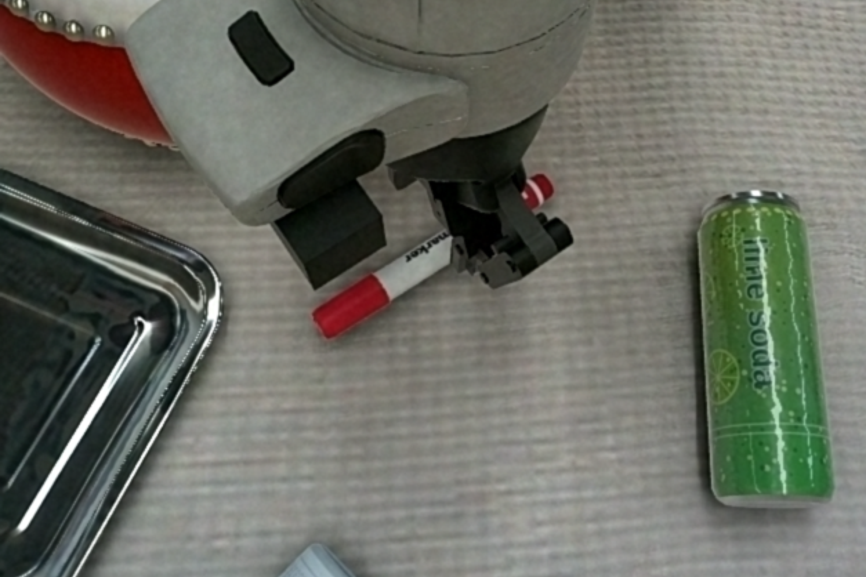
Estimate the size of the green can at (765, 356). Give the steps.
Actual size ≈ 15.1 cm
Edge pixels: (754, 190), (775, 507)
Size in the image = √((775 − 754)² + (507 − 190)²) = 318 px
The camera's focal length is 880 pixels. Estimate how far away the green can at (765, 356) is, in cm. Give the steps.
Distance from the camera = focal length × actual size ÷ size in the image = 880 × 15.1 ÷ 318 = 41.8 cm
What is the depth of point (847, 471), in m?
0.45
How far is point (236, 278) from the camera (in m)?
0.45
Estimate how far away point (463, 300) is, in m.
0.46
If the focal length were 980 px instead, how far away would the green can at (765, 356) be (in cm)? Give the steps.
Distance from the camera = focal length × actual size ÷ size in the image = 980 × 15.1 ÷ 318 = 46.5 cm
